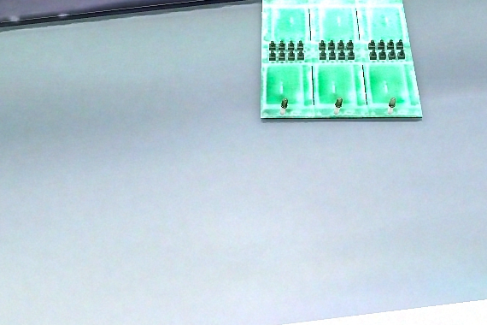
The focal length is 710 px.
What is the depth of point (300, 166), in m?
0.57
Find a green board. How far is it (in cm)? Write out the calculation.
Location: (331, 21)
Edges: (261, 58), (411, 57)
Span in pixels = √((411 - 261)² + (58 - 57)²) = 150 px
Physical span ≈ 13.6 cm
Depth = focal length · physical span / span in pixels = 710 · 13.6 / 150 = 64.4 cm
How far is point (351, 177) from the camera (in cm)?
56.6
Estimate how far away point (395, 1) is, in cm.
69.3
